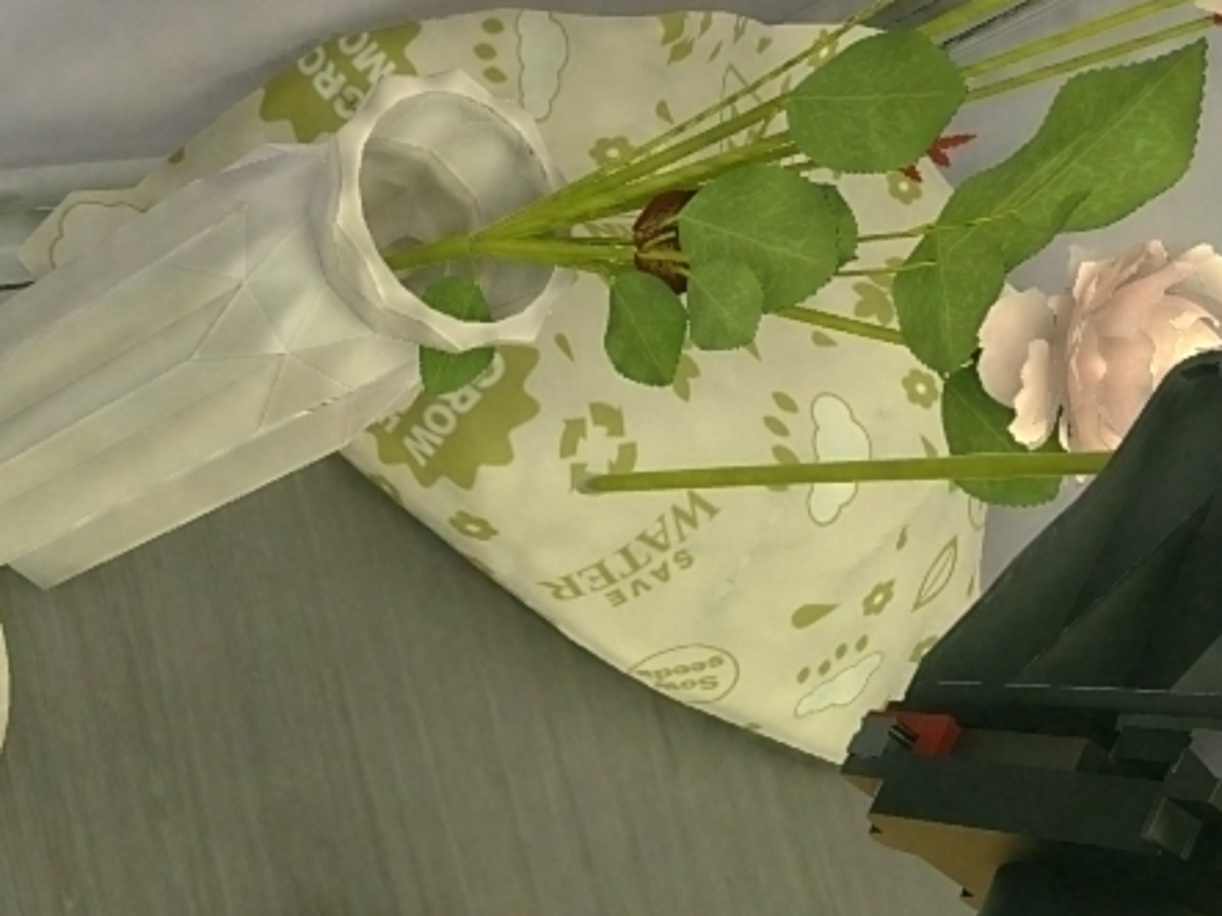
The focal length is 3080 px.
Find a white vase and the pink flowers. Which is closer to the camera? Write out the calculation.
White vase: at (244, 326), depth ≈ 76.1 cm
Pink flowers: at (964, 470), depth ≈ 55.3 cm
Comparison: 55.3 < 76.1
Closer: pink flowers
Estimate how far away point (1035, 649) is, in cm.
49.0
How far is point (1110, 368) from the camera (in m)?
0.641
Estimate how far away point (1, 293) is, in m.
0.963
